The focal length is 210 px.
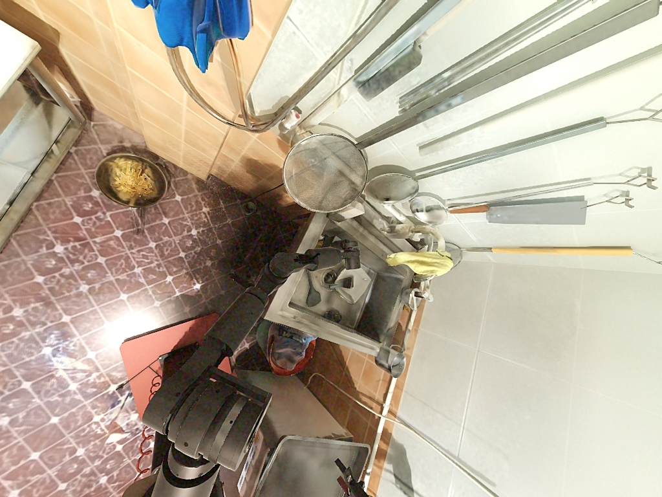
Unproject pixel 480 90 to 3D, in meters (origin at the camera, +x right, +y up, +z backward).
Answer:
(0.262, 0.276, -0.373)

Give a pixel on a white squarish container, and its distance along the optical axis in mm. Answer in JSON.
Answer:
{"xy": [359, 285], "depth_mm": 1327}

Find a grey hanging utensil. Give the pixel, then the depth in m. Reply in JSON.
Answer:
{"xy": [405, 59], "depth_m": 0.354}

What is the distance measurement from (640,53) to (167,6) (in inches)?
28.97

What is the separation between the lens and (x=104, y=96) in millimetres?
920

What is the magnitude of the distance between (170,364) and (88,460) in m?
0.59

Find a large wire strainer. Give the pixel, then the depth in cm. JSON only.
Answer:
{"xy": [337, 162], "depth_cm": 70.0}

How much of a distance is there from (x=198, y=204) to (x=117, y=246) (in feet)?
1.46

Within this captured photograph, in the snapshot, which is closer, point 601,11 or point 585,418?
point 601,11

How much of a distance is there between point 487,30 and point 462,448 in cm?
136.3

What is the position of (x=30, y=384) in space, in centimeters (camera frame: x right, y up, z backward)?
(-135.4, -61.1, -96.0)

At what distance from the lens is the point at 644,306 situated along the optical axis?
0.72 meters

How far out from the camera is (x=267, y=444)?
2.804ft

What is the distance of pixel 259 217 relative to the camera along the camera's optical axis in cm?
153.9

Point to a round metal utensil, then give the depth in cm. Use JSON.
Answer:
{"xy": [377, 187], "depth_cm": 75.7}

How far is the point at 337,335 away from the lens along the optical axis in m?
0.99

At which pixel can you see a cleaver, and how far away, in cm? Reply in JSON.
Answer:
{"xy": [574, 216], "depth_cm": 58.8}

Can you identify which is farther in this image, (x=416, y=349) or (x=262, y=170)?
(x=416, y=349)

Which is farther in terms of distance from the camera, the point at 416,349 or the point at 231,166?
the point at 416,349

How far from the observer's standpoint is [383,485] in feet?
3.50

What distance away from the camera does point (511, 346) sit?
36.52 inches

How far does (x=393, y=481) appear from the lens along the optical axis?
1041 mm
